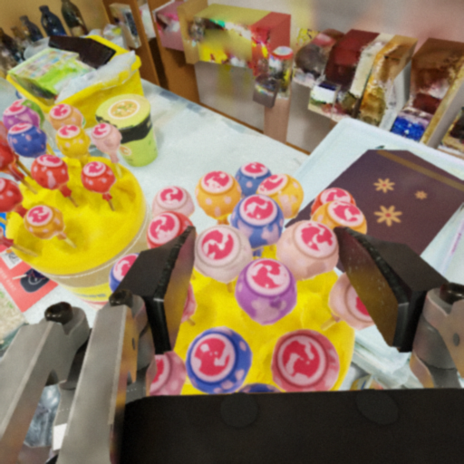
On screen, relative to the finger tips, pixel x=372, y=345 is lower.
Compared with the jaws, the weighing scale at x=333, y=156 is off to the right.
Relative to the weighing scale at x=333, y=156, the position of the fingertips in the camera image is lower.
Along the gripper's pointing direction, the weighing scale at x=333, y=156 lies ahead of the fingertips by 36.9 centimeters.
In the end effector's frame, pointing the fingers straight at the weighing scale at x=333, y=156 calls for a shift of 14.0 centimeters to the right and 2.5 centimeters down.
